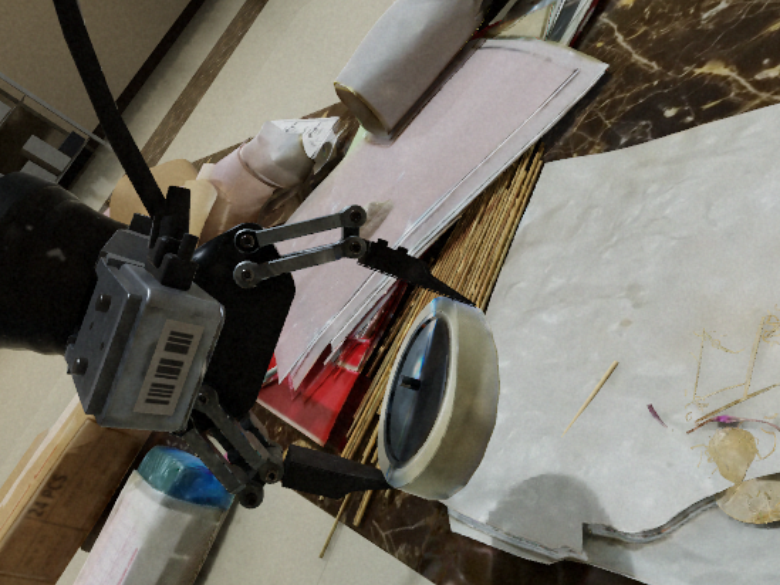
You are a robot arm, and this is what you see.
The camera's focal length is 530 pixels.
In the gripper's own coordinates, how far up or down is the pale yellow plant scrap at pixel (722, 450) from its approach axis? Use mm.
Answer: down 50
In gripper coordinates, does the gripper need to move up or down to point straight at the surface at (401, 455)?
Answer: down
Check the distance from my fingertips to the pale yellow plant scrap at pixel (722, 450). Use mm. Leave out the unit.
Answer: 236
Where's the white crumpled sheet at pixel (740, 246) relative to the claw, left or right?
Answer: right
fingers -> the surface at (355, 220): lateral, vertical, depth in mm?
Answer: left 25, up 69 and forward 129
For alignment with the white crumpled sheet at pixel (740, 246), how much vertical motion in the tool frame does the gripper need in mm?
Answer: up 54
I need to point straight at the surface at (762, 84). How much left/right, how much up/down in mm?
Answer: right 251 and up 169
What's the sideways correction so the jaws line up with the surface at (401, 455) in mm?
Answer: left 7
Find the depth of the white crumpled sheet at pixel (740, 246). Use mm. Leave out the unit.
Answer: 331
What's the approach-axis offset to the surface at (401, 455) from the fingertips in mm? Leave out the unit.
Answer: 141
